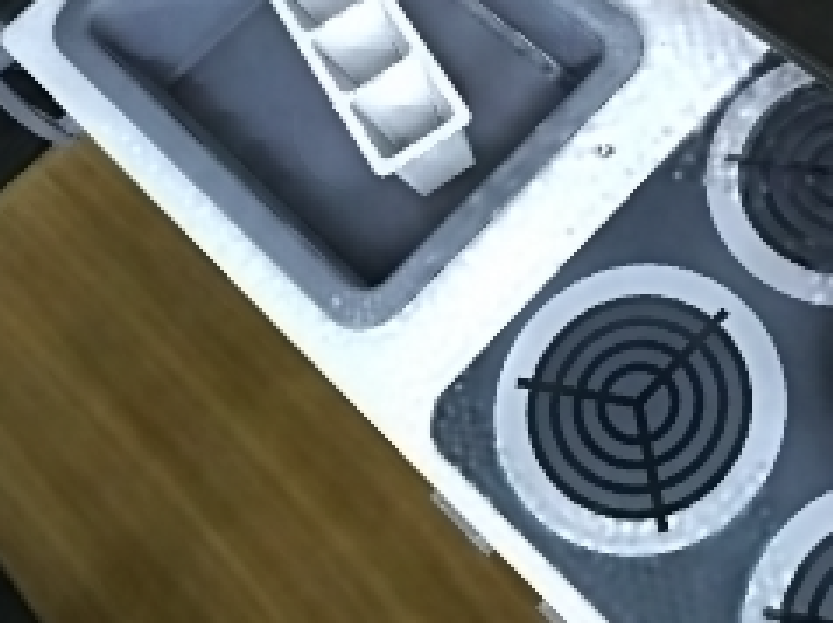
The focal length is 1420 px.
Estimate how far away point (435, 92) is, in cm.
68.0
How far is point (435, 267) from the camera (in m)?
0.60
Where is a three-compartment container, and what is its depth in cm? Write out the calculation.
Location: (344, 26)
Endpoints: (329, 95), (419, 35)
Span in pixels = sqrt((419 - 329)**2 + (95 - 35)**2) = 108 px
Real span ~ 5.1 cm
Depth = focal length * real span / span in pixels = 1420 * 5.1 / 108 = 67.1 cm
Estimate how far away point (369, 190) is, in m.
0.70
